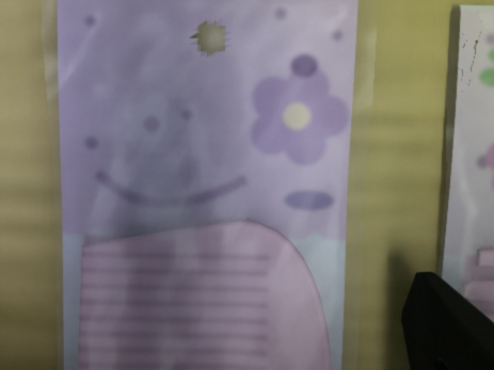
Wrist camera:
How far away along the pointing direction is point x=465, y=31 from the gripper fingertips, in cm? Round it.

3 centimeters

gripper has to go left to reach point x=465, y=62? (Y/N)

N

Along the approach axis only, how far from the fingertips to point x=465, y=62, in cm? Round it.

3 centimeters

Would a move to the left bring the gripper in line with point x=467, y=58? (Y/N)

N

Should you shift left or right to be lined up with point x=465, y=31?

Right

